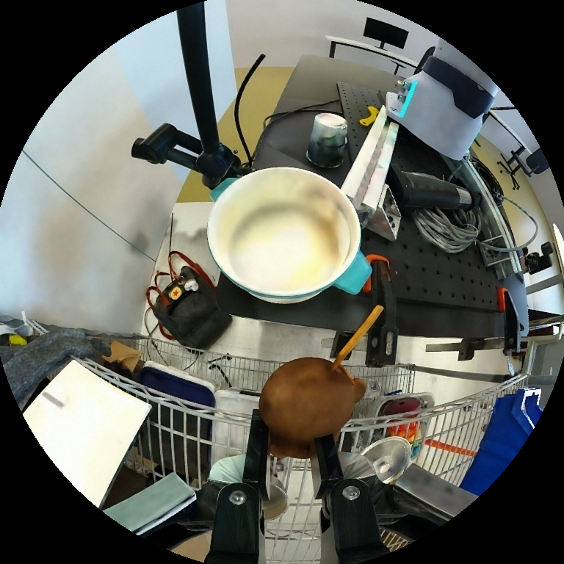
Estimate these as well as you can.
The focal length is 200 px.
Estimate how far from the lens pixel <288, 275> is. Measure in mm. Tell me briefly.
Its depth is about 202 millimetres.
Estimate how far from the lens the brown plush @ <299, 413> is. Measure in mm. Tell me briefly.
Its depth is about 59 millimetres.
Estimate how far from the lens the grey cloth @ <67, 339> is. Measure in mm. Tell me briefly.
Its depth is about 216 millimetres.
Estimate how far from the lens pixel <278, 109> is. Measure in mm. Tell me briefly.
Its depth is about 302 millimetres.
